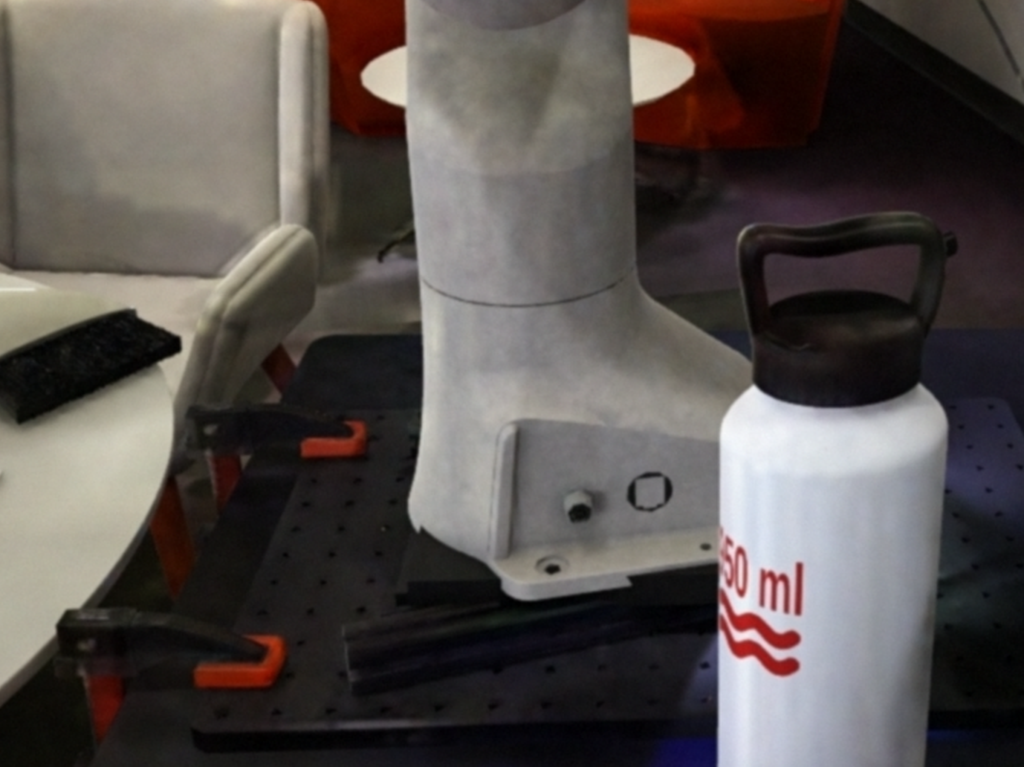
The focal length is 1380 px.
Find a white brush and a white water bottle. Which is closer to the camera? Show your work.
White brush: pixel (103, 341), depth ≈ 108.9 cm
White water bottle: pixel (832, 500), depth ≈ 51.2 cm
Compare the depths: 51.2 < 108.9
Answer: white water bottle
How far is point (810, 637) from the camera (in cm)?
53.3
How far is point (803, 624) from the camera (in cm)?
53.1
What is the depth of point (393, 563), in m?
0.761
